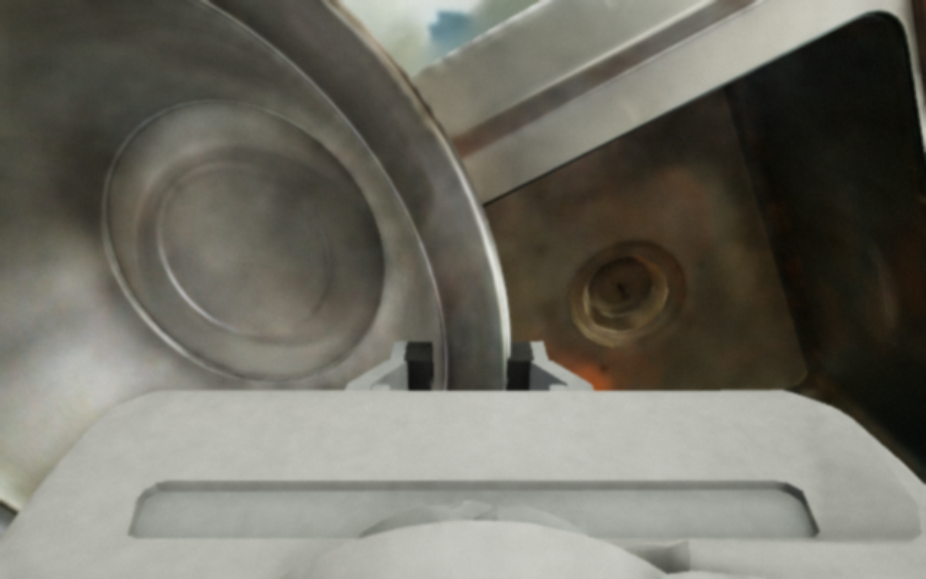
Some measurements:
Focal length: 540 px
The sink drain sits 39.4 cm from the gripper's fingertips.
